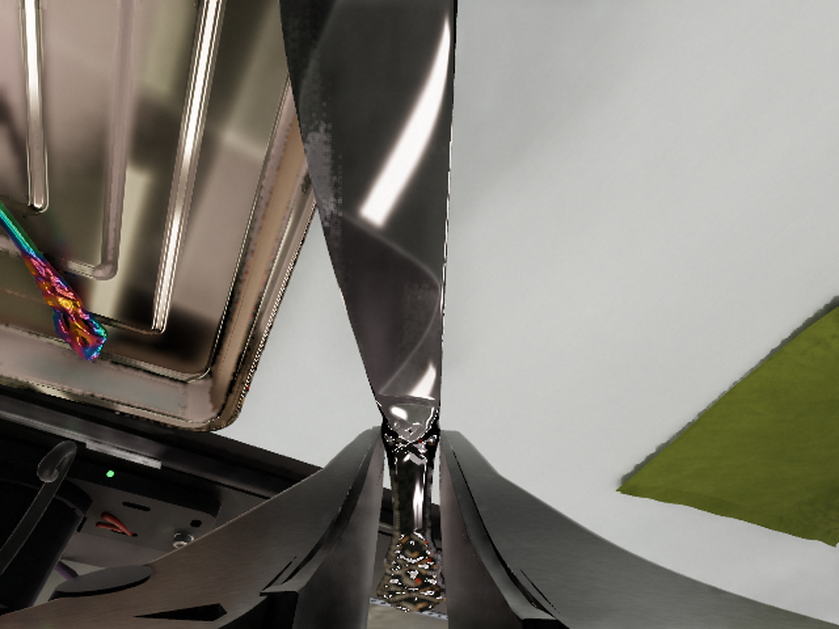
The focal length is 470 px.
[INFO] the purple blue metal fork at pixel (59, 302) lateral offset from jaws (centimetres; positive means left): 14.2
[INFO] the purple blue metal fork at pixel (59, 302) camera depth (centimetres): 19.0
